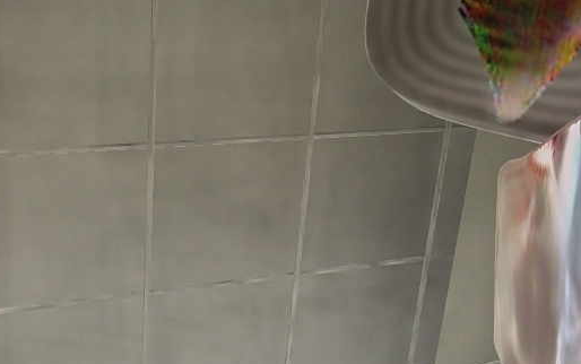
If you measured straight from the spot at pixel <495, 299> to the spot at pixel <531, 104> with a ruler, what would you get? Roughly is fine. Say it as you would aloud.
eight centimetres
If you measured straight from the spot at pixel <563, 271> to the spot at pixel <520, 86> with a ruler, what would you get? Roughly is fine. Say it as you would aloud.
seven centimetres
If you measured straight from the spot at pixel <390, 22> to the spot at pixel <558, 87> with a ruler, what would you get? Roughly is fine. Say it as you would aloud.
six centimetres
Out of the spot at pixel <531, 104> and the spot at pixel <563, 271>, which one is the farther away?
the spot at pixel <531, 104>
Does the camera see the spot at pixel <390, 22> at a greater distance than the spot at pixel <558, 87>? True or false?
true
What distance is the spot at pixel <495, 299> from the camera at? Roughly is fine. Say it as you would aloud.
thirty-three centimetres
